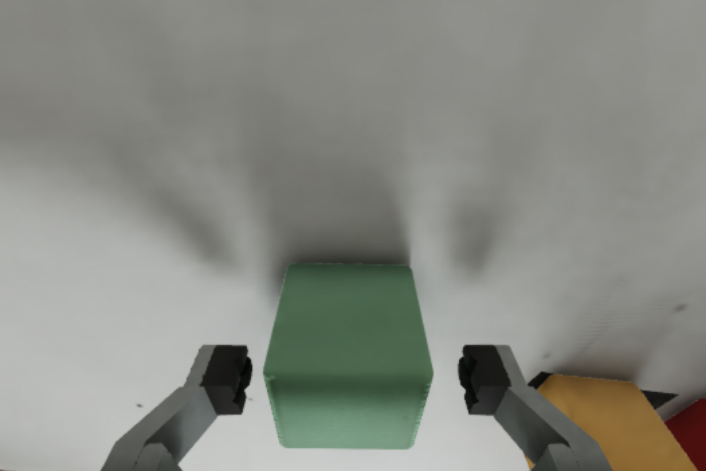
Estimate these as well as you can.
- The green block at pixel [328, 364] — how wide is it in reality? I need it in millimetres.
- 47 millimetres
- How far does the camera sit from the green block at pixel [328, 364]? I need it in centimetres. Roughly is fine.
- It's 9 centimetres away.
